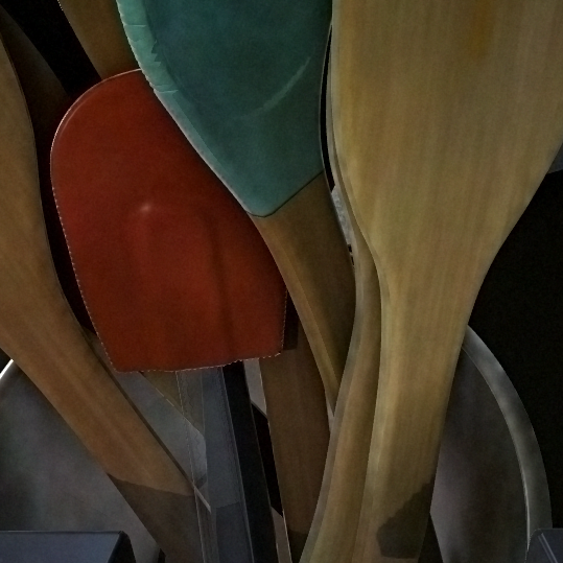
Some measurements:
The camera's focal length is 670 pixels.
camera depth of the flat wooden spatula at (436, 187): 14 centimeters.
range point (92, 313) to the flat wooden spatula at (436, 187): 9 centimeters.
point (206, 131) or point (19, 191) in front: Point (206, 131).
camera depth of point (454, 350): 17 centimeters.
